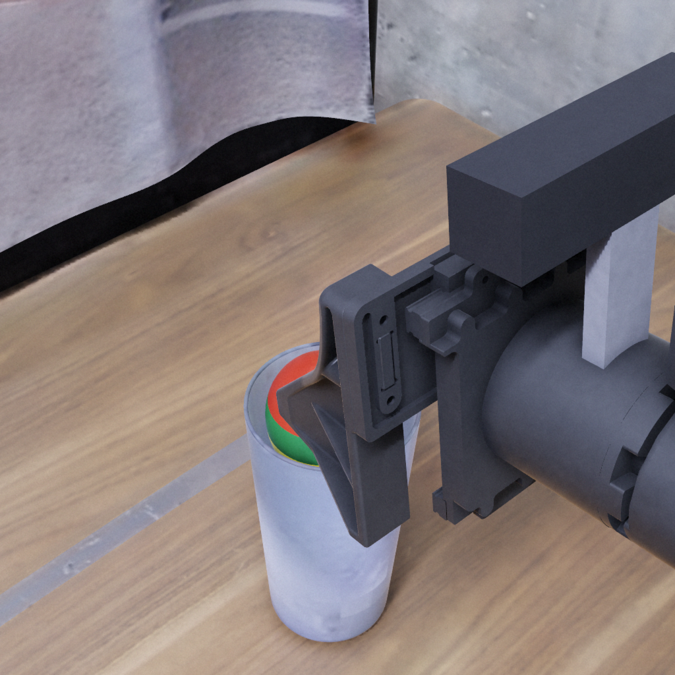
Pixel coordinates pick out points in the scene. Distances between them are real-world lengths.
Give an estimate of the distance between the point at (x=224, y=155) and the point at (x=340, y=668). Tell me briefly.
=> Around 20.3 inches.
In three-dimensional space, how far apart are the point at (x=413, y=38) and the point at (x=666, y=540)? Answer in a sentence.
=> They're about 33.9 inches apart.
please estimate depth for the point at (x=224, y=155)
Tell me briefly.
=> About 39.3 inches from the camera.
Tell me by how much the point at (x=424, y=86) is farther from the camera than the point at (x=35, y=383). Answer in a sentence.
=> I'd say 12.1 inches.
